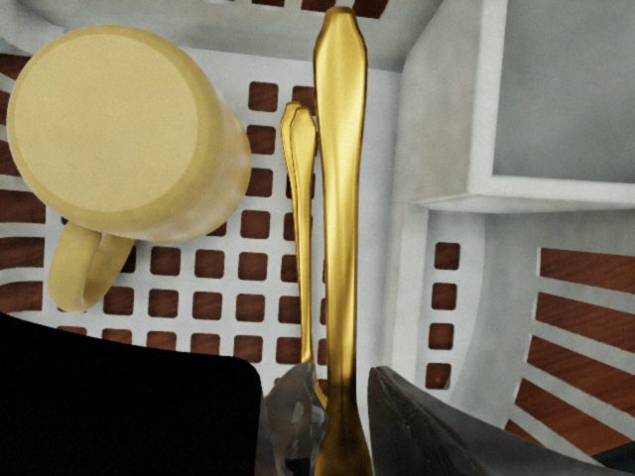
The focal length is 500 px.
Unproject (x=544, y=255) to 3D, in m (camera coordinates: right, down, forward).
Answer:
(0.128, 0.010, 0.281)

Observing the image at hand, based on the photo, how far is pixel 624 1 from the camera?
0.167 metres

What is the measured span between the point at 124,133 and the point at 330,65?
0.070m

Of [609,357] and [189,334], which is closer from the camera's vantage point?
[609,357]

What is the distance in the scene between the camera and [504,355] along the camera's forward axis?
0.836 feet

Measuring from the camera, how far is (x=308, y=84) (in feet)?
0.846

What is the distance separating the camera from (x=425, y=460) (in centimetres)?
6.3

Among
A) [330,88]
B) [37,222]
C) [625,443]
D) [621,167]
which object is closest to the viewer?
[330,88]

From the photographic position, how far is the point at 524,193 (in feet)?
0.554

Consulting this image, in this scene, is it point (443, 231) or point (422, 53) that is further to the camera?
point (443, 231)

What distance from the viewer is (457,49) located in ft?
0.597

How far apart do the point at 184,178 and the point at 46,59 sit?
0.053m

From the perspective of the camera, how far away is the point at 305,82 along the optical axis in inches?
10.14

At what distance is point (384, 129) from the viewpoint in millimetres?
263

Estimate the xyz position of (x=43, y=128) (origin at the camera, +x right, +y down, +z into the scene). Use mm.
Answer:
(-82, -33, 149)

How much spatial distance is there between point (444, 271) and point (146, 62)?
184 mm

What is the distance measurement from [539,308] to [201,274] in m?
0.189
